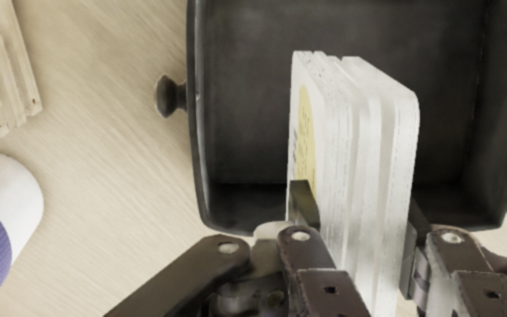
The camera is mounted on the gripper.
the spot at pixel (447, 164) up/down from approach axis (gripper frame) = down: 3.8 centimetres
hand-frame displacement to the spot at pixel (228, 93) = left: 4.5 centimetres, up: 0.8 centimetres, forward: 13.9 centimetres
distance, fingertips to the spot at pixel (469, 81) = 17.2 centimetres
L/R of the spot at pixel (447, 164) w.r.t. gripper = right
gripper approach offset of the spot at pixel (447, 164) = 13.8 centimetres
